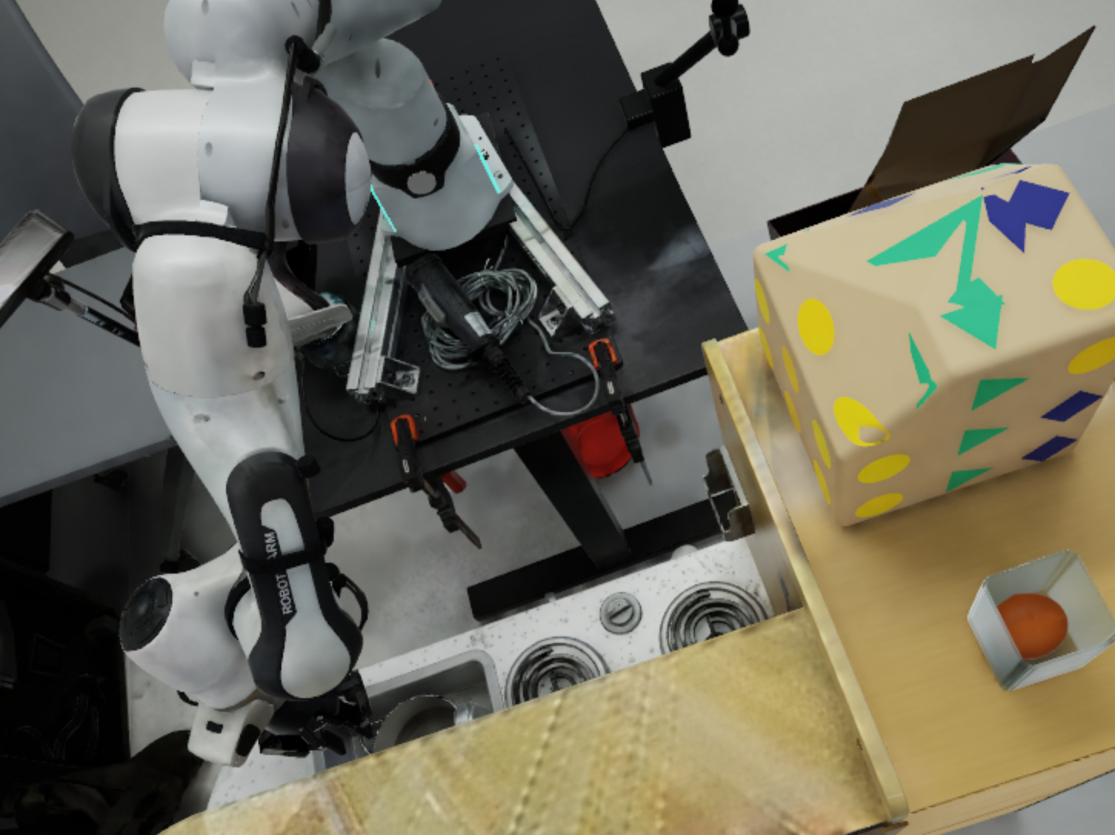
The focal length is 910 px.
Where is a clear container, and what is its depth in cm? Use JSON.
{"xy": [1077, 598], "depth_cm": 56.8}
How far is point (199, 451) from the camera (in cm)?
70.5
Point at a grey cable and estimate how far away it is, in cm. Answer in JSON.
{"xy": [495, 277], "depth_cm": 116.3}
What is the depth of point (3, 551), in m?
1.95
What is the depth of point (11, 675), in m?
1.68
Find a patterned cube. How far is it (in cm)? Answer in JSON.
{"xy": [1009, 280], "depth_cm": 51.7}
